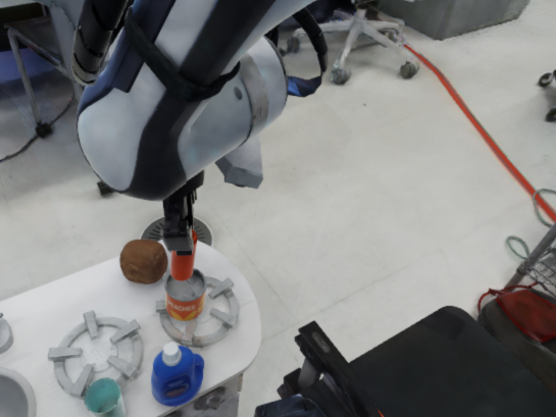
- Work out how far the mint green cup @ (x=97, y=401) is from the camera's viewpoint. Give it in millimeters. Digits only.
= 609
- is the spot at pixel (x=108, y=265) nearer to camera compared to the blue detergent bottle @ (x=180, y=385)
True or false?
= False
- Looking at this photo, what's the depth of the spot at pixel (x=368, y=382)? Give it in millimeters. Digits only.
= 375
